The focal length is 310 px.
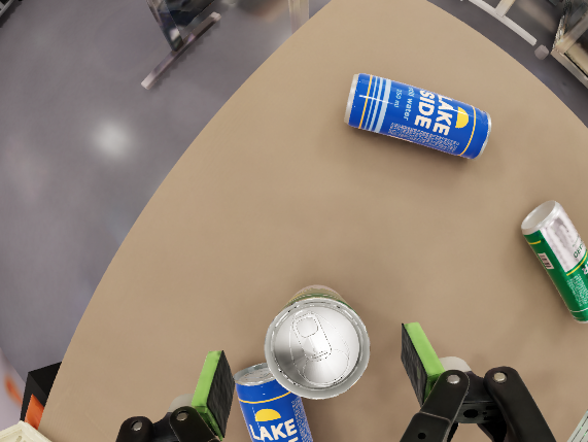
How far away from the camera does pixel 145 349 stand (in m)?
0.276

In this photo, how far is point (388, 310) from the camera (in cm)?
26.5

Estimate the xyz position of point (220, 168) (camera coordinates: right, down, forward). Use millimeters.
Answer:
(-73, -53, 299)

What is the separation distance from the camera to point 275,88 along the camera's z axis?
12.20 inches

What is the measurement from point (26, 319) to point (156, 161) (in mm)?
1204

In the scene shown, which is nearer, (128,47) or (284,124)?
(284,124)

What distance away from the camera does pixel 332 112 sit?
0.985 feet

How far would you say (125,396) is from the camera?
0.269 metres

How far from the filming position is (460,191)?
27.8 cm

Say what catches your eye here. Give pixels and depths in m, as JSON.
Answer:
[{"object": "green drink can", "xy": [325, 344], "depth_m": 0.142}, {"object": "blue drink can", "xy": [365, 103], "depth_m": 0.248}]

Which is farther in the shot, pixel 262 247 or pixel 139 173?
pixel 139 173

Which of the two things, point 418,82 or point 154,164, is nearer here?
point 418,82

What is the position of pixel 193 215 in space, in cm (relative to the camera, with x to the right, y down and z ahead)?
(-9.9, -0.6, 29.4)

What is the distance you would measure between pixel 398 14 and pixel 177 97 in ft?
4.148

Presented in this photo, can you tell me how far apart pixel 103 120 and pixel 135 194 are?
0.509 m

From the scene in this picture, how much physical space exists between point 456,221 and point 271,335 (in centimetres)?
22.0

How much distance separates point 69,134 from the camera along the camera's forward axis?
53.77 inches

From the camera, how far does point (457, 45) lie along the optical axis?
305 millimetres
